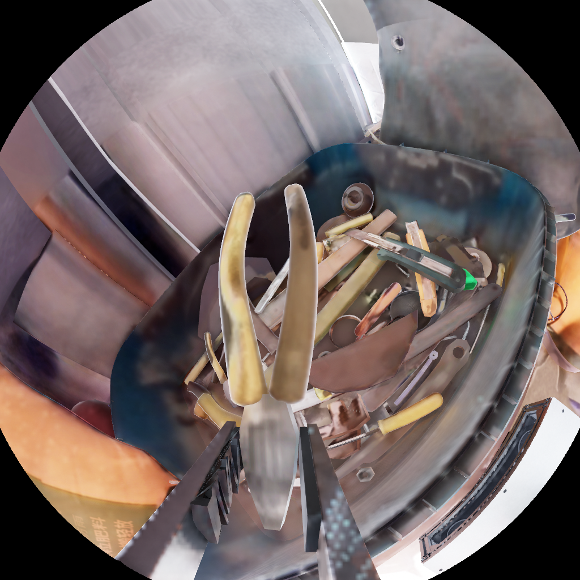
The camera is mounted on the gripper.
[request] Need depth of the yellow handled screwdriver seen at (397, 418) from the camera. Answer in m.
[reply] ~0.179 m
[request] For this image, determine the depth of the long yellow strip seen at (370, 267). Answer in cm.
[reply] ~30.9 cm
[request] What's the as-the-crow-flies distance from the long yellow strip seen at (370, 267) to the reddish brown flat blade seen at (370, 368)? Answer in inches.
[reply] ~6.0 in
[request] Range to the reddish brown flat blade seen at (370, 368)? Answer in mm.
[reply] ~214 mm
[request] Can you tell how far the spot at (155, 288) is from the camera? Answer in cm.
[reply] ~32.7 cm
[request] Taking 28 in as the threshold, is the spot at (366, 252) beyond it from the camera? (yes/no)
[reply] no
